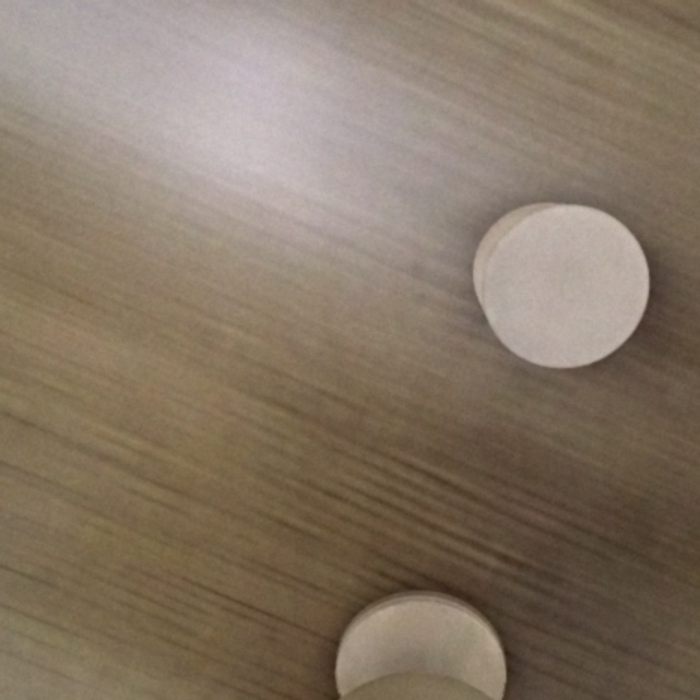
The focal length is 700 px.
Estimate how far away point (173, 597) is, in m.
0.173
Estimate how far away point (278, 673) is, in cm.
17.7
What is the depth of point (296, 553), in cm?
16.9
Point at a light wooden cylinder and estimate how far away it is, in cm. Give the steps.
Location: (568, 287)
Edges: (474, 285), (648, 285)
Size in pixels = 648 - 474 = 174 px
Real size ≈ 3.1 cm
Depth = focal length * real size / size in pixels = 700 * 3.1 / 174 = 12.5 cm
